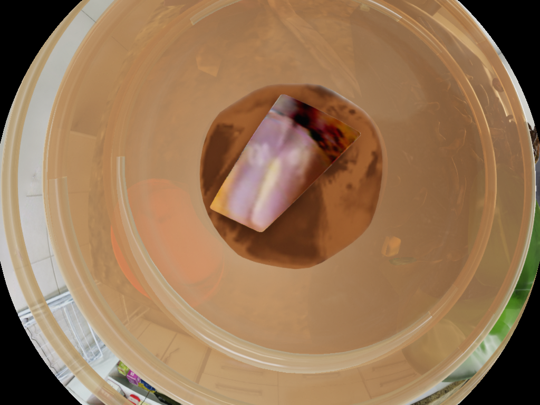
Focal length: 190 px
(1) How far does the camera sit from the small tapered slab near <244, 193>? No need to be exact. Tell me briefly.
Solution: Roughly 6 centimetres from the viewpoint.
(2) Give me the depth of point <220, 128>. No need to be exact. Tell me briefly.
Solution: Approximately 7 centimetres.
(3) Give the 3D distance separating point <311, 204> and point <220, 128>. No need to be exact. Tell me briefly.
Solution: Approximately 5 centimetres.
